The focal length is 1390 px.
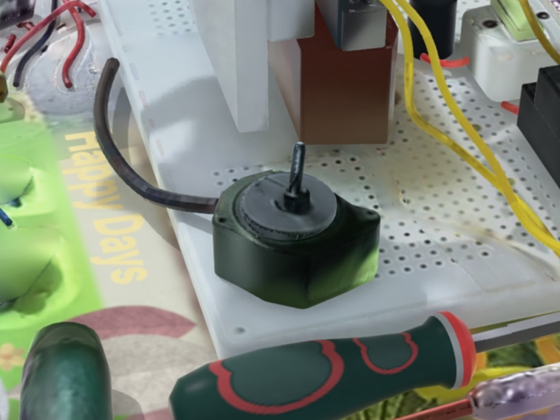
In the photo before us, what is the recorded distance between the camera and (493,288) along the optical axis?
483 millimetres

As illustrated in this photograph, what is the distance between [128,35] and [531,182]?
0.191 meters

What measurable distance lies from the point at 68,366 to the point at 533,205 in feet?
0.613

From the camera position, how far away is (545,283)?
1.591ft

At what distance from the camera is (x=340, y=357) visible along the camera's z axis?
0.443 m

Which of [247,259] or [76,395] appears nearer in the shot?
[76,395]

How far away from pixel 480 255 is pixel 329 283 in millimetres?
60

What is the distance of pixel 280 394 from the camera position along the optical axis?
17.01 inches

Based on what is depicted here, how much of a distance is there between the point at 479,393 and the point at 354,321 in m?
0.050

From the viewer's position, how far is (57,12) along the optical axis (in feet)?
2.067

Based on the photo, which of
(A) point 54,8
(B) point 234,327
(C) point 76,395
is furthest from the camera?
(A) point 54,8

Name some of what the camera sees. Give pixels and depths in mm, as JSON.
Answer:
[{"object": "small motor", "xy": [261, 252], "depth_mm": 463}]

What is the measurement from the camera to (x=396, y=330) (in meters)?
0.477

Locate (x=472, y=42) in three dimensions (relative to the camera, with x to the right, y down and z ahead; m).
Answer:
(0.079, -0.069, 0.569)

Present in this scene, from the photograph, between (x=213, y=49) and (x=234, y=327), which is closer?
(x=234, y=327)

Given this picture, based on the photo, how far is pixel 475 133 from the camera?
47.1cm

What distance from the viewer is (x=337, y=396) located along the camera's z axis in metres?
0.439

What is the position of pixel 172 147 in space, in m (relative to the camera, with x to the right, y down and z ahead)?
(-0.042, -0.024, 0.544)
